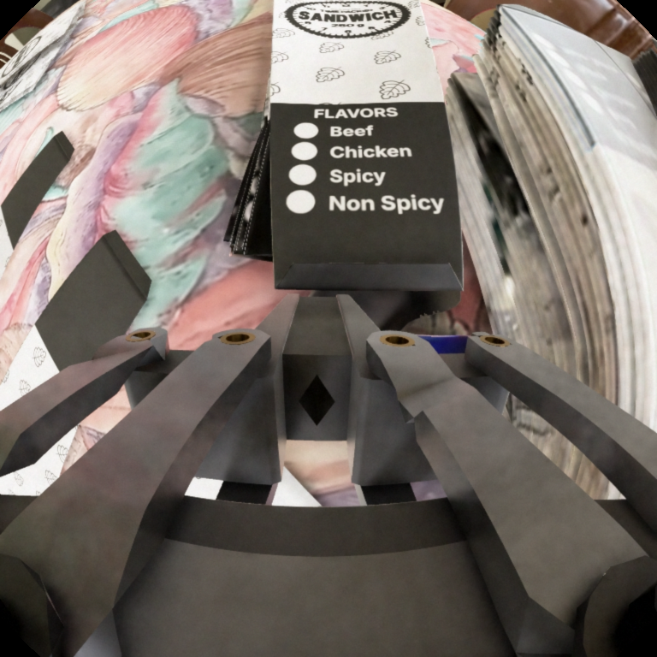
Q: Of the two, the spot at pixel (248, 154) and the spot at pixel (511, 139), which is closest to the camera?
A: The spot at pixel (511, 139) sits closer.
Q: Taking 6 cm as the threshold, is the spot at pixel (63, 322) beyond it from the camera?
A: yes
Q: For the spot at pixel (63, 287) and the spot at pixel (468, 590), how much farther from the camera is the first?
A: Around 11.6 cm, I think.
